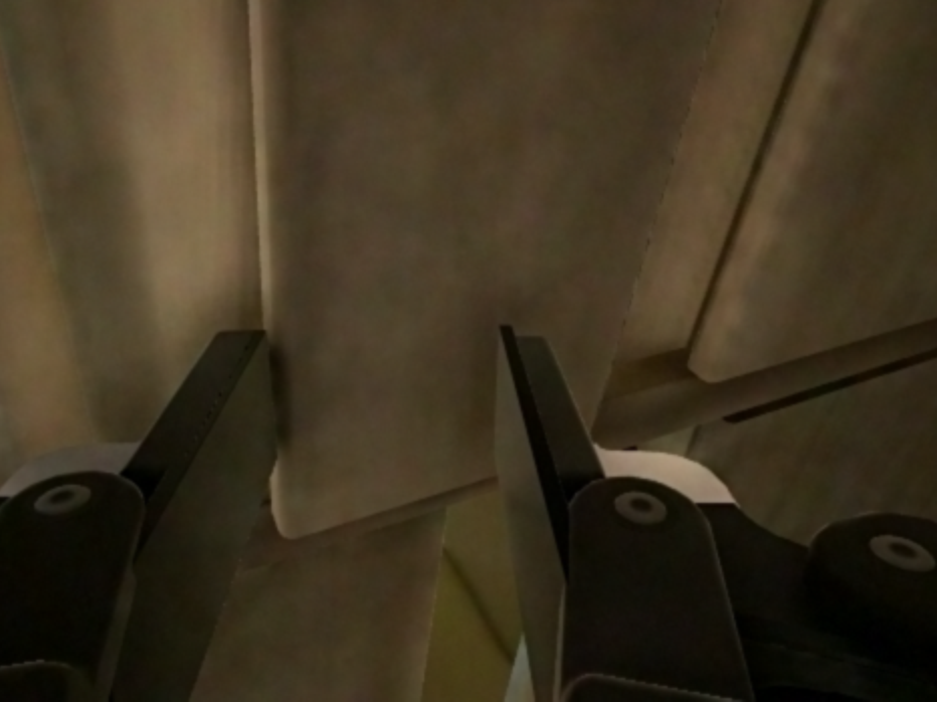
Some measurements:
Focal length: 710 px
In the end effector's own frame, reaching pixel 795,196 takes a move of 8.1 cm right, 2.0 cm up and 4.8 cm forward.
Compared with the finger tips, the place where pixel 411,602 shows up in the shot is lower.
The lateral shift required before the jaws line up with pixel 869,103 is 9.3 cm right.
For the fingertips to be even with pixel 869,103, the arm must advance 4.9 cm.
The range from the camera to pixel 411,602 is 18.9 cm.
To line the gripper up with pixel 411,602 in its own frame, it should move 0.2 cm right and 9.0 cm down.
